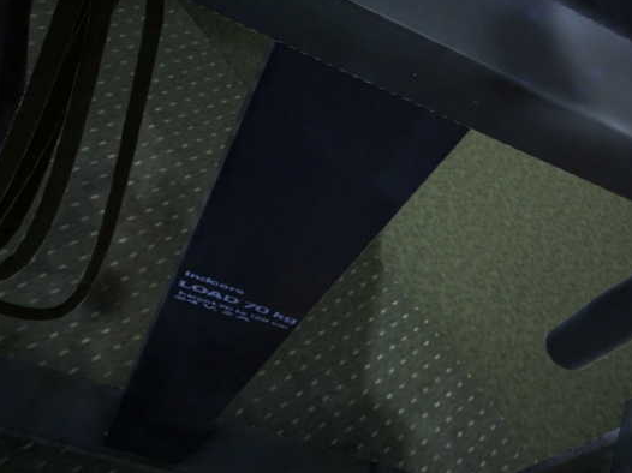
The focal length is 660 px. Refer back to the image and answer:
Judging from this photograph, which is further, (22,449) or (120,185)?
(22,449)

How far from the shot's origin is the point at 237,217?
1.043 ft

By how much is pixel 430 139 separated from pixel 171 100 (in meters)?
0.84

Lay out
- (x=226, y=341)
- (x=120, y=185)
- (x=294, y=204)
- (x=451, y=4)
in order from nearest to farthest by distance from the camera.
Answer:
1. (x=451, y=4)
2. (x=120, y=185)
3. (x=294, y=204)
4. (x=226, y=341)

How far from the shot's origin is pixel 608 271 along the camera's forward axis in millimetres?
1236

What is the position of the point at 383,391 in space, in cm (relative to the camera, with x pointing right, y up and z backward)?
(9.4, -21.5, -91.2)

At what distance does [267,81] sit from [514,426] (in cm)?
87.8

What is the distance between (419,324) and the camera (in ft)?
3.25

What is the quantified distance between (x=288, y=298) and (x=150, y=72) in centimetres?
18.0

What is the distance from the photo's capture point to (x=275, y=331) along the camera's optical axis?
0.41m

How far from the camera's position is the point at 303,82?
24.0 cm

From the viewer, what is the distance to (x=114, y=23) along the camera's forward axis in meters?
1.07

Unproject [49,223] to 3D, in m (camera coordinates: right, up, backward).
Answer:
(-0.085, 0.004, -0.215)

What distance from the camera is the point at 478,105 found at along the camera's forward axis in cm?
13.4

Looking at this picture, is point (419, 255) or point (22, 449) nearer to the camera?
point (22, 449)

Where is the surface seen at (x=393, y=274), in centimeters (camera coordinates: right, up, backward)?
(12.3, -6.0, -104.5)

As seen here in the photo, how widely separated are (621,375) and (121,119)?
3.014 feet

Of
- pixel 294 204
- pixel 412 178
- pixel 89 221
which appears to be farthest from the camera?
pixel 89 221

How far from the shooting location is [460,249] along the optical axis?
3.690 feet

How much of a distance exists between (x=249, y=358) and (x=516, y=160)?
986mm

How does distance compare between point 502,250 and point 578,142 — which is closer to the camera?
point 578,142

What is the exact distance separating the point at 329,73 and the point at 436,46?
4.50 inches

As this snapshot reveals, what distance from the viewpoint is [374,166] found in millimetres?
271
